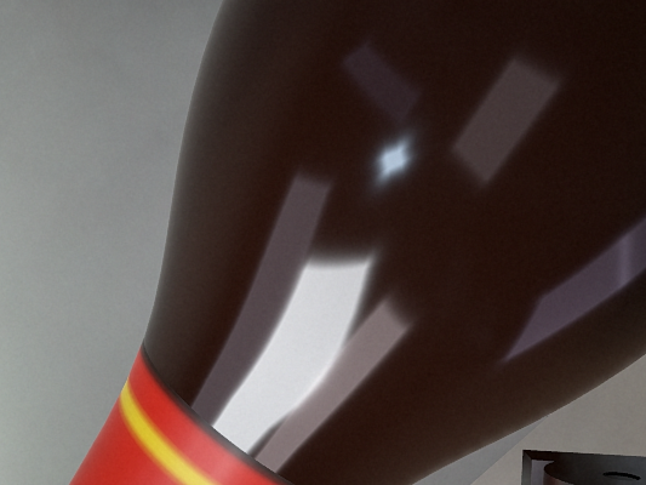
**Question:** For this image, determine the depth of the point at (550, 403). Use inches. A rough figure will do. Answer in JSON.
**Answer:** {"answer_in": 4}

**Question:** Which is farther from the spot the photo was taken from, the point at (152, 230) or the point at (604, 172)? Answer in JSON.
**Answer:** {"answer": "point at (152, 230)"}

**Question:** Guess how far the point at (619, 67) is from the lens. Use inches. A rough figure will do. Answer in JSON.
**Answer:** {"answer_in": 3}

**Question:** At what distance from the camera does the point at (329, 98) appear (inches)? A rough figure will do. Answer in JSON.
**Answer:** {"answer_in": 3}

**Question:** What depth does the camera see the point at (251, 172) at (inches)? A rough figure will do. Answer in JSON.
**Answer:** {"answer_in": 3}

